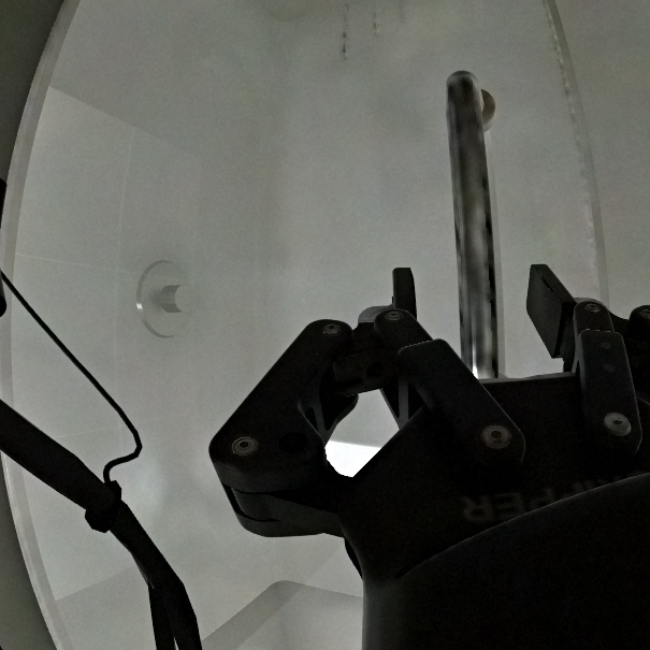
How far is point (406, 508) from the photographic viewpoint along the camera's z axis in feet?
0.225

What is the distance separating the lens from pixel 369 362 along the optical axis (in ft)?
0.398

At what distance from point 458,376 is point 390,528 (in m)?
0.037

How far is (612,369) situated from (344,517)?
66 millimetres

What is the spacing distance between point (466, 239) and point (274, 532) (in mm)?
174

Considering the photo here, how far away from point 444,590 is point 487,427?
0.128 feet

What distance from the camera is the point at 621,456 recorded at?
64 millimetres

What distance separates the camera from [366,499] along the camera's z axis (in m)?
0.072

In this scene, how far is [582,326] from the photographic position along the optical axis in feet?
0.340

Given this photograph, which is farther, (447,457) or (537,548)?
(447,457)

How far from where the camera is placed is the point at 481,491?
69 millimetres

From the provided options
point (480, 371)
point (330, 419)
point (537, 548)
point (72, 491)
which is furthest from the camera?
point (480, 371)

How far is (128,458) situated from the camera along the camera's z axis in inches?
11.17

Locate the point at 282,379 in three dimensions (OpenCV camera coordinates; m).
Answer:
(-0.010, 0.013, 0.101)

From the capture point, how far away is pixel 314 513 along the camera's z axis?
79 millimetres

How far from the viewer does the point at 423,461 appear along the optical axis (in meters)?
0.077

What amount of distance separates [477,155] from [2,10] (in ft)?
2.795

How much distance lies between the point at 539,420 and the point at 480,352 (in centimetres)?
13.6

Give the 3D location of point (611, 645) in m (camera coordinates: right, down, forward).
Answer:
(0.022, 0.029, 0.023)

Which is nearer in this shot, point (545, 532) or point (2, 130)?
point (545, 532)

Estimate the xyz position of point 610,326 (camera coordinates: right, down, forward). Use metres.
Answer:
(0.080, 0.002, 0.101)

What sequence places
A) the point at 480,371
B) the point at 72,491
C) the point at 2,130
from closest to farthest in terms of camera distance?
the point at 72,491, the point at 480,371, the point at 2,130

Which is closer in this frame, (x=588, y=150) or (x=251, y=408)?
(x=251, y=408)
